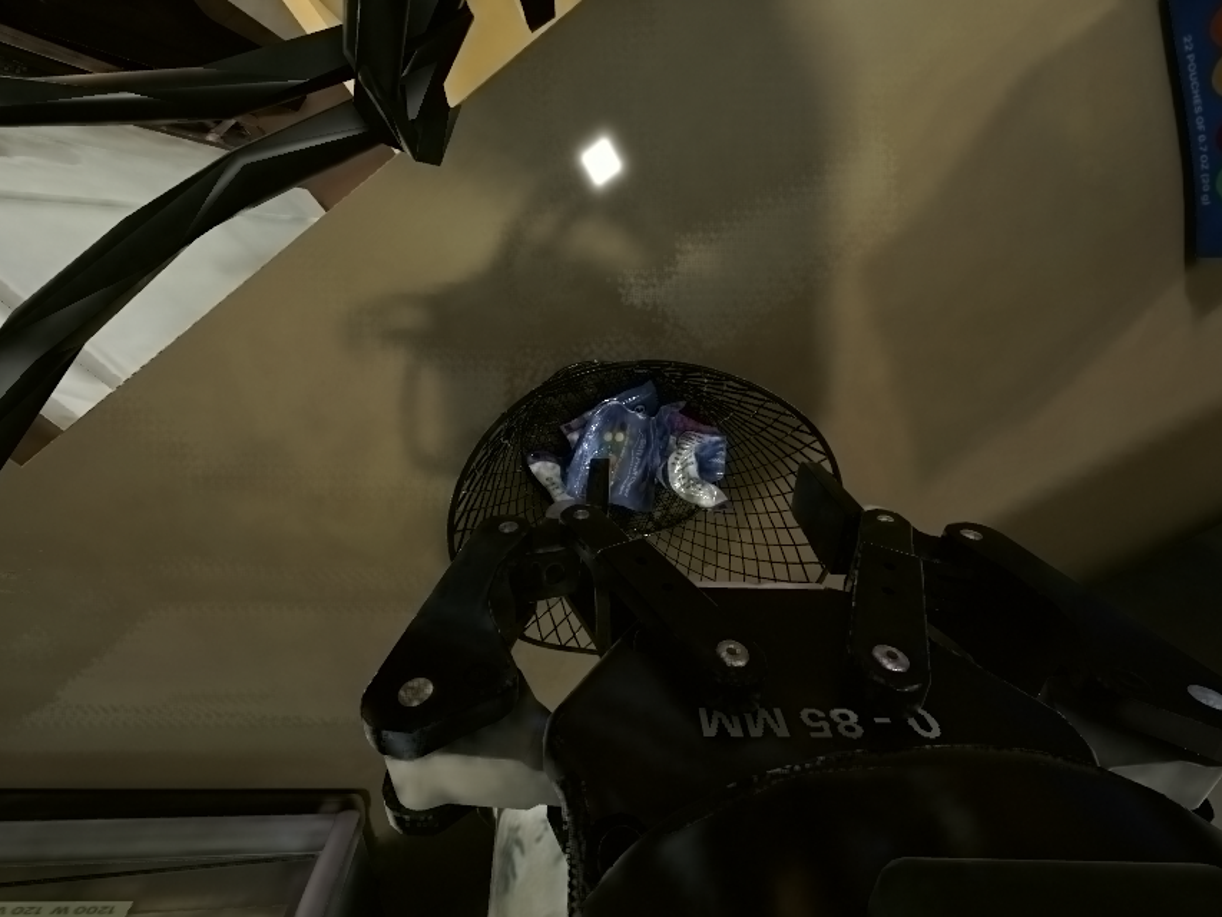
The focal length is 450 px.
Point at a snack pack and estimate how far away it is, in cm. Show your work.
Position in the image: (691, 474)
Edges: (655, 460), (724, 454)
Apparent size = sqrt((724 - 655)**2 + (460 - 454)**2) = 69 px
True size ~ 4.2 cm
Distance = focal length * true size / apparent size = 450 * 4.2 / 69 = 27.4 cm
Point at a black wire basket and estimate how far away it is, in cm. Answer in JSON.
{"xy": [592, 370], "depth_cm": 18.2}
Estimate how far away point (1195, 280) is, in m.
0.314
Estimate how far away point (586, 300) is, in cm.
27.7
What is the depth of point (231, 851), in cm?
38.6
